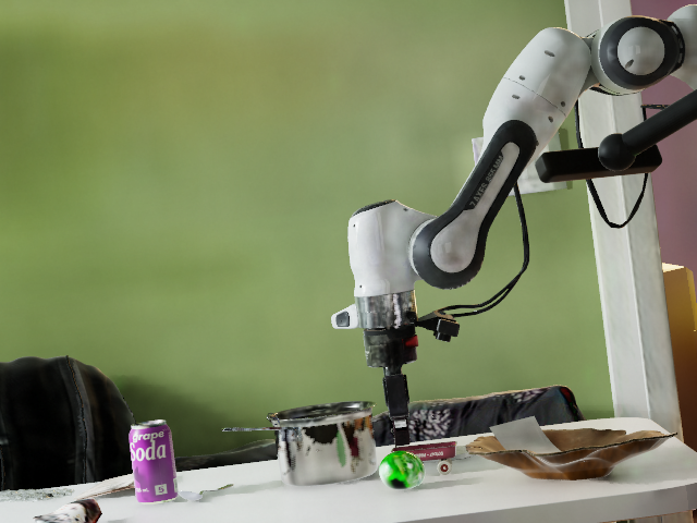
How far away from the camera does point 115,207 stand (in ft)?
12.981

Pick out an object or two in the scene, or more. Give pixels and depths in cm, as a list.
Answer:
- clear plastic bag (58, 493): 324.1 cm
- green ball (408, 466): 285.7 cm
- silver pot (329, 433): 300.2 cm
- wooden bowl (589, 455): 270.1 cm
- purple can (146, 439): 302.8 cm

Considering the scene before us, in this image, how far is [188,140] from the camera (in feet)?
12.963

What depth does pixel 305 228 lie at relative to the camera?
3.949 meters

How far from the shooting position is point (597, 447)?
2.675 metres

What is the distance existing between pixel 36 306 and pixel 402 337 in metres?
1.316

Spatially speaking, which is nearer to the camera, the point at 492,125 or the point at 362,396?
the point at 492,125

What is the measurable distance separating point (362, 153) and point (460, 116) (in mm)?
208

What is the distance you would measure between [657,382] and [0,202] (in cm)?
134.9

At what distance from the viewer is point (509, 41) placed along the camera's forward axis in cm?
393.7

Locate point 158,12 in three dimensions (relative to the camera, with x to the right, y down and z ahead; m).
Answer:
(-0.378, -0.495, 3.947)

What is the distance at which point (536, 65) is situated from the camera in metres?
2.842

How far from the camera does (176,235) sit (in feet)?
12.977

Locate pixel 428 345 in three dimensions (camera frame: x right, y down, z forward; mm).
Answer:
(159, 168, 3947)

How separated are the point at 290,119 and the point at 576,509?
1.523 metres

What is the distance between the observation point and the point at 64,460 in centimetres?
355.7

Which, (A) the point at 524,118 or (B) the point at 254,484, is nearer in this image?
(A) the point at 524,118

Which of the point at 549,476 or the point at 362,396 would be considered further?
the point at 362,396
